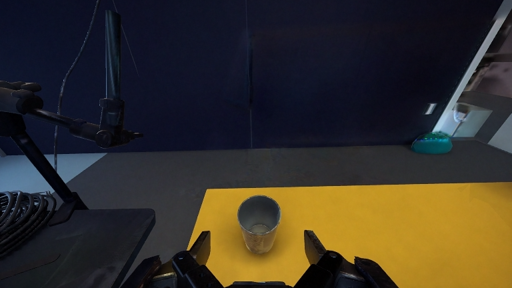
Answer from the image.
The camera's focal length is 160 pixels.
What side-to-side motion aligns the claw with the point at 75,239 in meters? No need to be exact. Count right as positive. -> -0.32
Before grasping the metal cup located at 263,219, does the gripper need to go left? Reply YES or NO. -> NO.
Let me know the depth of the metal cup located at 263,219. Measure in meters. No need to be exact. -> 0.29
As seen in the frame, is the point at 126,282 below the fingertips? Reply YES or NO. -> YES.
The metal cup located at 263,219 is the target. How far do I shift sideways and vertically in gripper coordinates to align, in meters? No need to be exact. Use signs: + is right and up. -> [0.01, -0.04]
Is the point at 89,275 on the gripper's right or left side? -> left
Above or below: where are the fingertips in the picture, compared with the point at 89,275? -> Above.
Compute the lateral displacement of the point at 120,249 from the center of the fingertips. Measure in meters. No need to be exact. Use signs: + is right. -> -0.23
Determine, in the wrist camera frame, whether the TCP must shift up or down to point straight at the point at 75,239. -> down
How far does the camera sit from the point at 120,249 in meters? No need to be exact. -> 0.27
